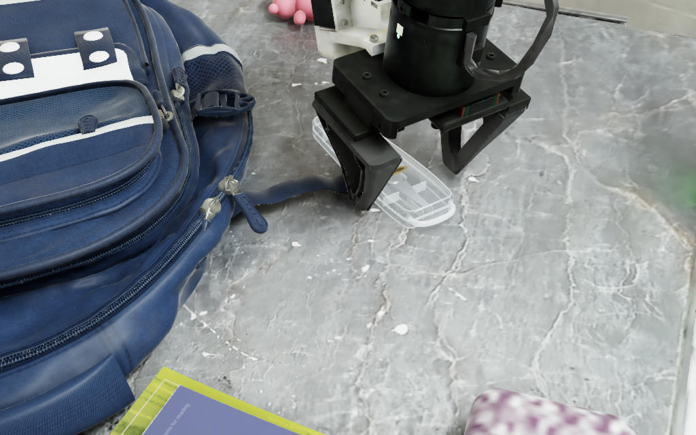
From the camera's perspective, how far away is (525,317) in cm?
49.7

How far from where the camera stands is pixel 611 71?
72.8cm

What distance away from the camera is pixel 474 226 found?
562mm

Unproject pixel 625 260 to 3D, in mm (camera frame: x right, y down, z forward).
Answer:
(176, 27, 537)

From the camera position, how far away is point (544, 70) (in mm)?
728

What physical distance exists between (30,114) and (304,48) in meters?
0.271

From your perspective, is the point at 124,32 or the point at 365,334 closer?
the point at 365,334

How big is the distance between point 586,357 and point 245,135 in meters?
0.261

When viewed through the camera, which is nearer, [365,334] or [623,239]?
[365,334]

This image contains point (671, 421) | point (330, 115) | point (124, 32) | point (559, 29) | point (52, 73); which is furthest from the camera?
point (559, 29)

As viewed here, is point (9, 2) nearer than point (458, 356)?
No

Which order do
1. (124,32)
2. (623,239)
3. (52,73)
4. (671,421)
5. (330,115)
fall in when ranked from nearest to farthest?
1. (671,421)
2. (330,115)
3. (623,239)
4. (52,73)
5. (124,32)

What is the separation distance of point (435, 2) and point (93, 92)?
0.260 meters

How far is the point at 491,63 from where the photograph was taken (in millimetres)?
518

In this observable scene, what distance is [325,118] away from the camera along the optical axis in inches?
20.21

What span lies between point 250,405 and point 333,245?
0.148 m

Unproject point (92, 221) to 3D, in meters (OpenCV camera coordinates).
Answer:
(-0.139, 0.002, 0.460)

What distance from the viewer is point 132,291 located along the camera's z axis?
44.3 cm

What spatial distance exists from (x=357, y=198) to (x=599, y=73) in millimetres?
291

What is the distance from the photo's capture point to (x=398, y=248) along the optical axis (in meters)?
0.544

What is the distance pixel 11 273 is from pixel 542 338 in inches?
11.36

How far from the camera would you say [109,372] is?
0.421 m

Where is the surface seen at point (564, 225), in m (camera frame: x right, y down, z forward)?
(0.144, 0.006, 0.563)
